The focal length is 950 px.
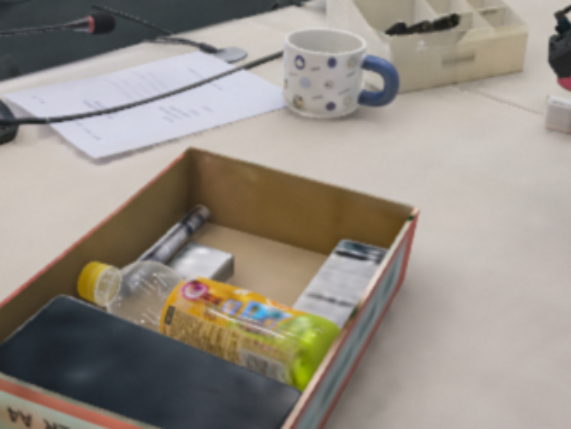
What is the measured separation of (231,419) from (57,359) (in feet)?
0.43

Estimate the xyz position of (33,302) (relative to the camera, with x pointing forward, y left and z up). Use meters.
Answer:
(0.695, 0.184, -0.064)

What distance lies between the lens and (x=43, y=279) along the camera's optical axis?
0.70 m

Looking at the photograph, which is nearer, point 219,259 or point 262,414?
point 262,414

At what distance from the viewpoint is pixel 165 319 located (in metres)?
0.69

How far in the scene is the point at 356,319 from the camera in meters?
0.68

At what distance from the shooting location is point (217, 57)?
4.235 ft

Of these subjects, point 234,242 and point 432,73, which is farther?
point 432,73

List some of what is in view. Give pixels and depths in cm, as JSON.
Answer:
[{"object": "white mug", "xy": [336, 61], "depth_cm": 108.6}, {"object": "marker", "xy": [164, 247], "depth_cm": 82.6}, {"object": "white paper sheet", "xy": [233, 90], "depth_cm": 118.9}]

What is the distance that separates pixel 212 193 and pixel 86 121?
262 millimetres

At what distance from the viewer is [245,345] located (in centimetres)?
66.6

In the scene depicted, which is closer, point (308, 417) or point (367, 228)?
point (308, 417)

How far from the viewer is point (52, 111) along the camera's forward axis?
1.10 m

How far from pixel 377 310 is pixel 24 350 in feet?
0.88

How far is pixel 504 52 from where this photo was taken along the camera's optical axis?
49.65 inches

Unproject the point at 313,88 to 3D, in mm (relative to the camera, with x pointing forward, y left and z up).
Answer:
(1102, -33, 146)

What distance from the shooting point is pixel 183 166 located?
0.87m

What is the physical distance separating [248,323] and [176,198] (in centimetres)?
23.8
